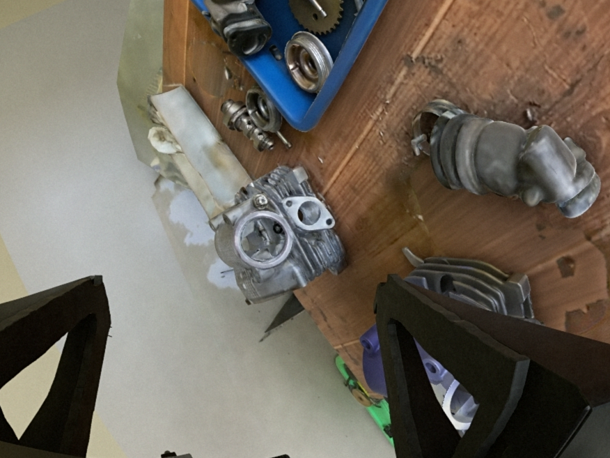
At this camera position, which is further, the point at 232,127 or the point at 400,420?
the point at 232,127

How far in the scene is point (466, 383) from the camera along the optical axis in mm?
68

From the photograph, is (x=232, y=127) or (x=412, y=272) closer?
(x=412, y=272)

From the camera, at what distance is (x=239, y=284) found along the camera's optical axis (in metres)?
0.421

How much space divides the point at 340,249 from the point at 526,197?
25.4 cm

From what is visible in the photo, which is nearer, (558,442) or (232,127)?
(558,442)

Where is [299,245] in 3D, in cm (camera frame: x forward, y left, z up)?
(38.7, 0.5, -1.5)

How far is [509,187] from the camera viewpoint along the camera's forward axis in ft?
0.617

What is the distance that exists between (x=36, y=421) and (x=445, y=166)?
0.678 feet

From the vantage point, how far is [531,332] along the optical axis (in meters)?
0.066

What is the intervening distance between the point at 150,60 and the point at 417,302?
1040 mm

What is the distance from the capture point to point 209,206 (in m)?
0.579

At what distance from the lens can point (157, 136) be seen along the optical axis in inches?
22.30

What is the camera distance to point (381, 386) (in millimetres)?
283

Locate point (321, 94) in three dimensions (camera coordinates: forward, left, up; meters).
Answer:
(0.271, -0.012, 0.088)

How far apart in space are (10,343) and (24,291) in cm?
157.9

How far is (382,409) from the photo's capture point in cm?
145.2
